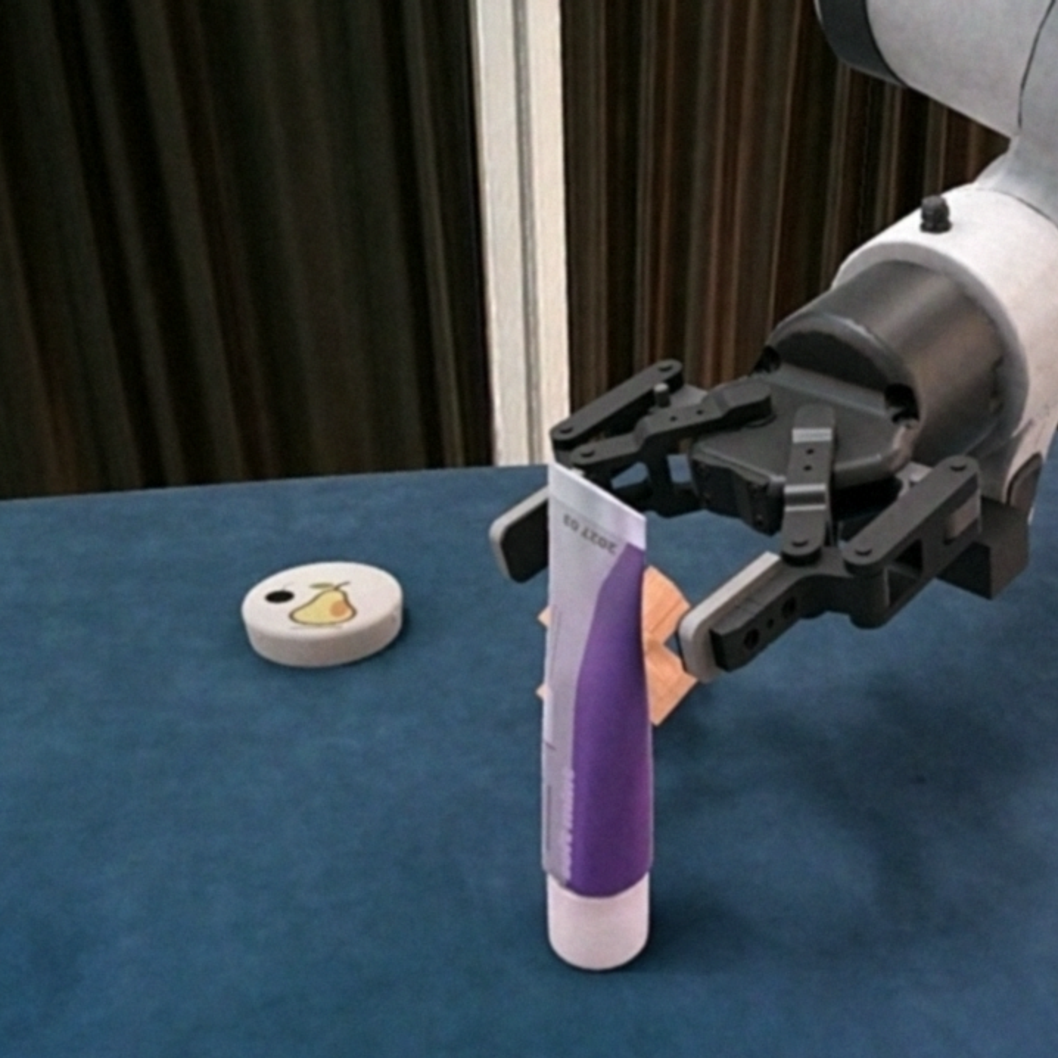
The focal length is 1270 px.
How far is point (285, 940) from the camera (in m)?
0.42
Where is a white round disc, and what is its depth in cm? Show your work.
Position in the image: (293, 624)
Edges: (246, 625), (402, 603)
Size in pixels = sqrt((402 - 246)^2 + (625 - 603)^2) = 158 px
True size: about 6.9 cm
Distance = focal length * true size / size in pixels = 1270 * 6.9 / 158 = 55.5 cm
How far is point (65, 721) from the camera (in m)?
0.54
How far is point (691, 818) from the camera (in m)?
0.49
